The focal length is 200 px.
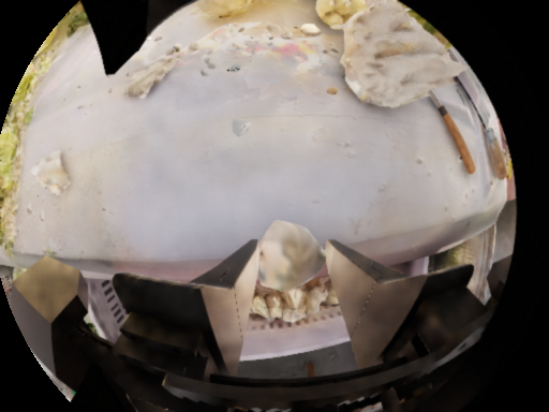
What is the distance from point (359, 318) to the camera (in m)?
0.067

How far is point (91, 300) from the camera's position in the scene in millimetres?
229

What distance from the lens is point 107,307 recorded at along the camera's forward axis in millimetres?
269

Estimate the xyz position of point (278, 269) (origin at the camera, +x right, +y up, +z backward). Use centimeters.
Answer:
(0.2, -3.5, -10.2)

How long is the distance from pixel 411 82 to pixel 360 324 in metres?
0.204

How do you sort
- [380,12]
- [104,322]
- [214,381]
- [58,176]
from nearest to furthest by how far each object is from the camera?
[214,381] → [380,12] → [58,176] → [104,322]

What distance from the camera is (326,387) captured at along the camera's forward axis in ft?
0.081

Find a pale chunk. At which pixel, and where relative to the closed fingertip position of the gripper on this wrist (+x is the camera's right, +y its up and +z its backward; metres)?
(283, 260), offset (-0.004, -0.005, 0.008)

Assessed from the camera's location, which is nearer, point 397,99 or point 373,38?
point 373,38

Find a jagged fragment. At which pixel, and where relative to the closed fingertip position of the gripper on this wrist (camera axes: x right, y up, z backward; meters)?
(58, 175), offset (-0.264, 0.061, -0.013)

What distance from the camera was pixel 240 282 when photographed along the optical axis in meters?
0.067

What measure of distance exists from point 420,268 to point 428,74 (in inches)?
12.29

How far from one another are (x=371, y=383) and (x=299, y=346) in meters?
0.297

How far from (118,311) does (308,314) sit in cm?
42.6

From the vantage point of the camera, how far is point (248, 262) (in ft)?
0.256

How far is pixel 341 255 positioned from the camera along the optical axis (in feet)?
0.285

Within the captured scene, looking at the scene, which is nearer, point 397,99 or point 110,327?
point 397,99

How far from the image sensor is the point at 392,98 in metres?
0.150

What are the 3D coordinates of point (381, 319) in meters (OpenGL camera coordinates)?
(0.037, -0.039, -0.053)
